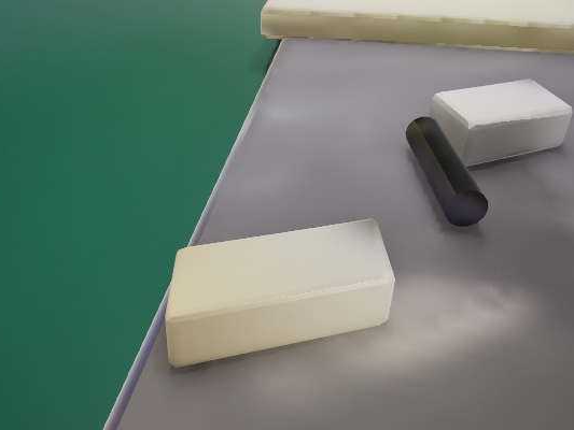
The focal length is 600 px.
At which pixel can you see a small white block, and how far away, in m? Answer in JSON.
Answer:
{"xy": [517, 130], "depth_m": 0.219}

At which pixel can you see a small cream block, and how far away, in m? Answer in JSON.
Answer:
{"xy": [297, 290], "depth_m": 0.132}

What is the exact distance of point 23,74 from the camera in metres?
0.343

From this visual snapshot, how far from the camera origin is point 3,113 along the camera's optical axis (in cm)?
29.8

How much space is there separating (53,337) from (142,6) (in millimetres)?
372

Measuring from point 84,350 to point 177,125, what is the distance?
0.500 ft

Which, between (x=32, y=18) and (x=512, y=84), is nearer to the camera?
(x=512, y=84)

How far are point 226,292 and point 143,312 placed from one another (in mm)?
62

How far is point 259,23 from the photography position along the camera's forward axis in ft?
1.493

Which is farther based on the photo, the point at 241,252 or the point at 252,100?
the point at 252,100

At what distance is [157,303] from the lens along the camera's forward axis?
186 mm

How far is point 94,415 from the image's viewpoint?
150 mm

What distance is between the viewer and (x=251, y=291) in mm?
130

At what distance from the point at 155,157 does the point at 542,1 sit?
0.264 metres

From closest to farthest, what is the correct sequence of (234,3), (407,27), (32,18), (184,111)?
(184,111) < (407,27) < (32,18) < (234,3)

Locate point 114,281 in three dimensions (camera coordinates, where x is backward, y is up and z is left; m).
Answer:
(-0.194, -0.022, 0.056)

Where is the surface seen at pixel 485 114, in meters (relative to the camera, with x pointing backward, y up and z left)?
(-0.214, 0.036, -0.071)

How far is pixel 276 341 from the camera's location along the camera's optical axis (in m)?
0.137

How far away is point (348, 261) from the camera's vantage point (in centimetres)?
14.3
